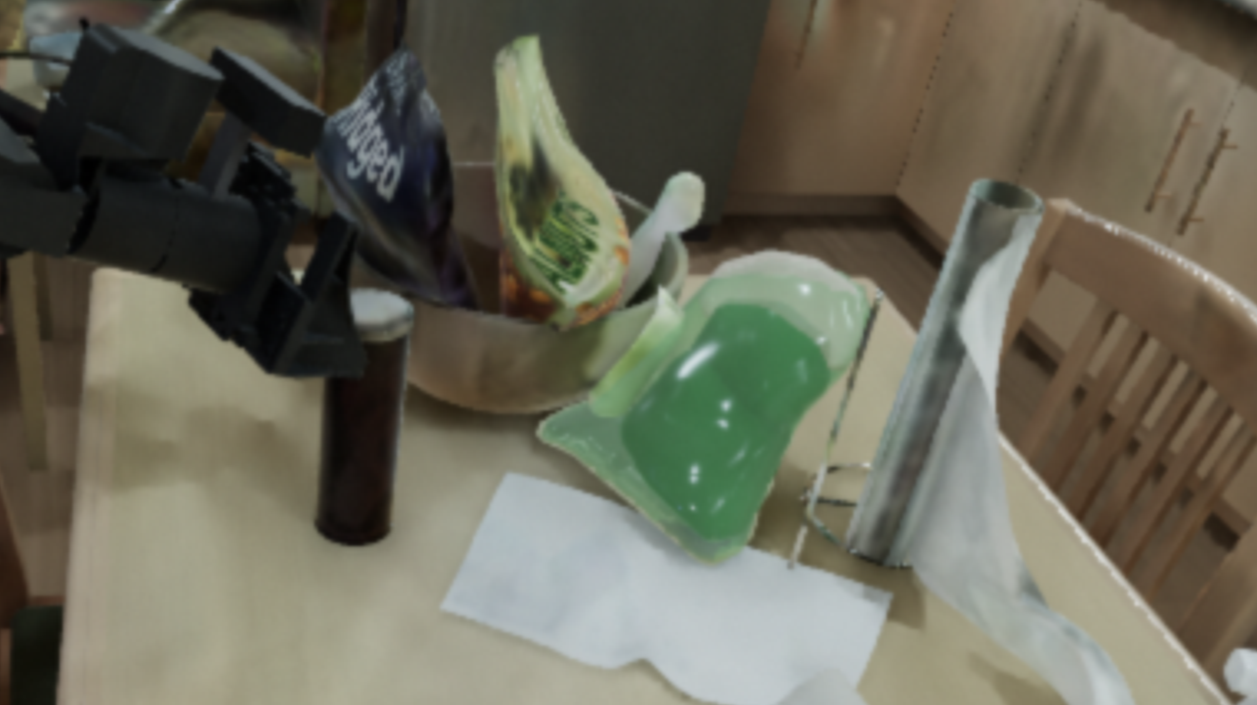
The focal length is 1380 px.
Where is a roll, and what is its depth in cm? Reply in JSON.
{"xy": [951, 537], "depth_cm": 92.7}
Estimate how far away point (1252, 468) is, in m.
2.27
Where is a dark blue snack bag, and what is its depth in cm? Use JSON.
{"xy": [391, 157], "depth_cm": 92.9}
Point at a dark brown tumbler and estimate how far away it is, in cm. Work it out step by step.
Position in the image: (355, 455)
Edges: (321, 433), (400, 440)
Apparent span = sqrt((400 - 321)^2 + (440 - 433)^2) = 79 px
Actual span ≈ 5.3 cm
Depth = focal length * actual span / apparent span = 1380 * 5.3 / 79 = 92.6 cm
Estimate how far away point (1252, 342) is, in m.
1.13
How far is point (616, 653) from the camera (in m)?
0.88
